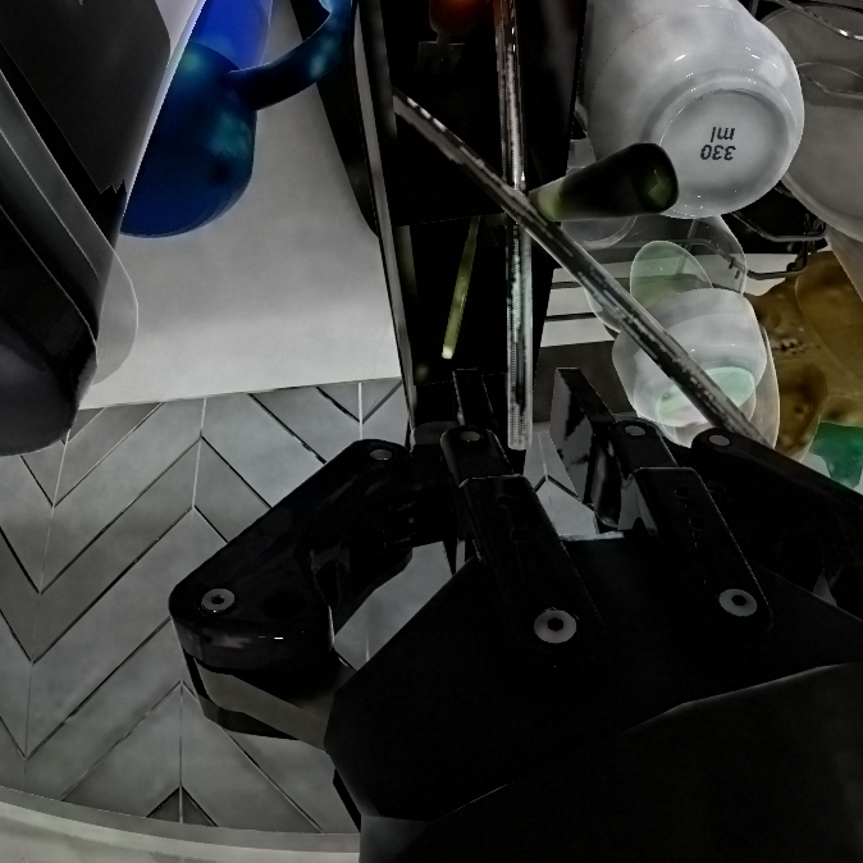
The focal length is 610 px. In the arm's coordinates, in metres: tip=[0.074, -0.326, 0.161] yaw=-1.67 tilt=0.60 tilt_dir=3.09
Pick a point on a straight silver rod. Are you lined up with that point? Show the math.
Straight silver rod: pixel (516, 398)
Spot straight below the gripper: (459, 121)
Offset right in the picture ≈ 0.003 m
Offset up in the picture ≈ -0.010 m
Picture right, in the arm's axes = (cos(yaw), sin(yaw)) = (cos(-1.67), sin(-1.67)) = (-0.099, -0.995)
Picture up, in the arm's axes = (-sin(yaw), cos(yaw)) = (0.995, -0.099)
Move = offset right × picture right + offset up × picture up = 0.003 × (-0.099, -0.995) + (-0.010) × (0.995, -0.099) = (-0.010, -0.002) m
New position = tip + move = (0.074, -0.326) + (-0.010, -0.002) = (0.064, -0.328) m
Length of the move = √((-0.010)² + (-0.002)²) = 0.010 m
Lined up (within 0.02 m)? 0.010 < 0.02, so yes
